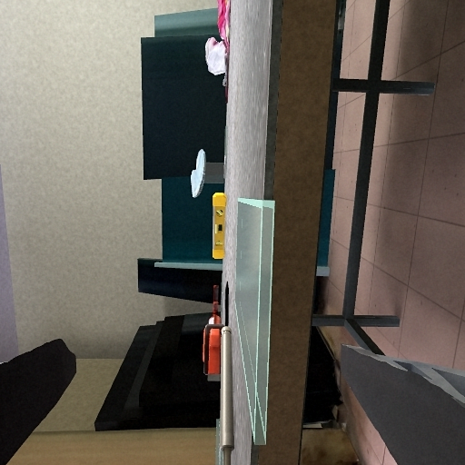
Is the target, the surface at (x=273, y=163), left or right of where the fingers are?
Answer:
Pretty sure it's right.
The brass-coloured glass cutter at (x=226, y=413): lateral and vertical shift needed to align the TCP? Roughly is fine.
Answer:
Translate 0cm right and 15cm down.
In 3D, how far are the fingertips from the surface at (x=226, y=431)? Roughly is fine.
Answer:
The surface at (x=226, y=431) is 26cm away.
